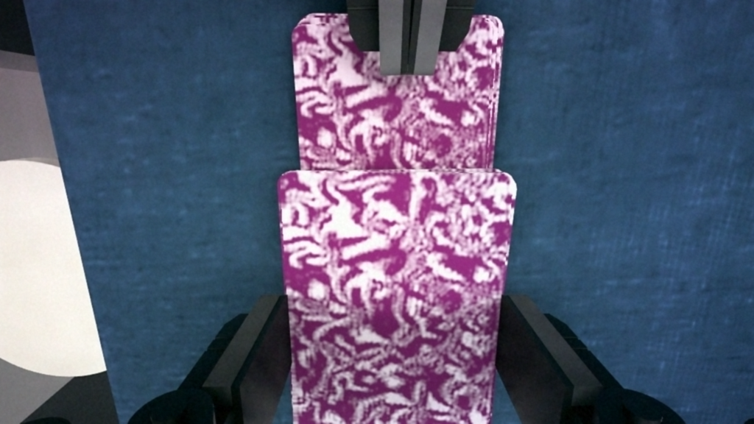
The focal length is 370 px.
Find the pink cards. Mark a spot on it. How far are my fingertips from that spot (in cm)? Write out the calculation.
Where the fingertips would meet: at (393, 330), depth ≈ 10.0 cm
Pink cards: at (362, 315), depth ≈ 9.9 cm
Forward = object depth - fingertip depth = 9.9 - 10.0 = -0.1 cm
Right of the fingertips ≈ -0.8 cm
Down from the fingertips ≈ -0.4 cm
Distance = √(forward² + right² + down²) = √((-0.1)² + (-0.8)² + (-0.4)²) = 0.9 cm
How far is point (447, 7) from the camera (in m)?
0.081
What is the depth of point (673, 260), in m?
0.128
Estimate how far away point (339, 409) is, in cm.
10.7
